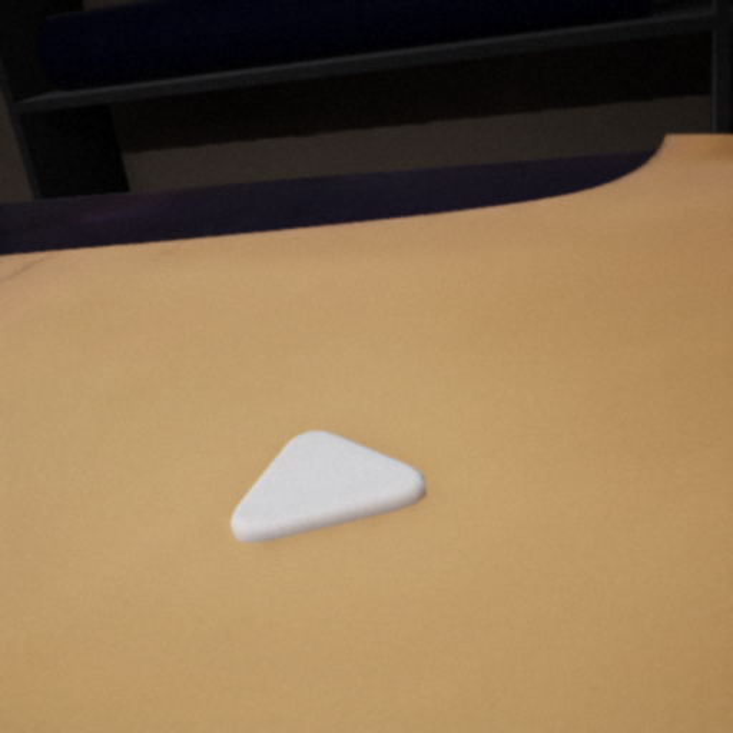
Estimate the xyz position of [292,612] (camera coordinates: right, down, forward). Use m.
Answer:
(-0.012, 0.041, 0.158)

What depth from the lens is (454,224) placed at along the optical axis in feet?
1.193

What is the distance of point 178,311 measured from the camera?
317 mm

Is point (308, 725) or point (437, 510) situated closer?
point (308, 725)

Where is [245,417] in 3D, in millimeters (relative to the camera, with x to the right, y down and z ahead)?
(-30, 12, 232)

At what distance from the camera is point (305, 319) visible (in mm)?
291

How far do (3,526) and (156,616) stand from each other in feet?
0.183

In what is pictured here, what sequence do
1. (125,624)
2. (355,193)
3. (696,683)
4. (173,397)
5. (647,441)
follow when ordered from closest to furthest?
(696,683) < (125,624) < (647,441) < (173,397) < (355,193)

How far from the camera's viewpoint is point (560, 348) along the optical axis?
243mm

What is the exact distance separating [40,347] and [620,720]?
232 mm

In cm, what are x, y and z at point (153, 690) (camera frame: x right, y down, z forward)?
(-3.3, 5.0, 14.5)

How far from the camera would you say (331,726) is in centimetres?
13.3

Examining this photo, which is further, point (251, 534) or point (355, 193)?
point (355, 193)

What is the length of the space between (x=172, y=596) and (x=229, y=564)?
0.039 ft

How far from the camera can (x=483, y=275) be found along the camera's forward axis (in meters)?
0.304

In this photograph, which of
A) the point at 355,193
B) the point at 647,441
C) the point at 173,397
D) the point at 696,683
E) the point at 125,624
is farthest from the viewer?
the point at 355,193

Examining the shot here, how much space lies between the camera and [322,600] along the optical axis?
159mm

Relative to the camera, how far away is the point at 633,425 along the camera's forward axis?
0.199m

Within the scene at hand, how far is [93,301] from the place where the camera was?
1.117ft

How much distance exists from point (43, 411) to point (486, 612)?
151mm

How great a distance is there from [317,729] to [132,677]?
34 millimetres

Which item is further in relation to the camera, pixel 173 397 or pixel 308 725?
pixel 173 397

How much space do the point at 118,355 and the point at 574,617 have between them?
0.596 feet
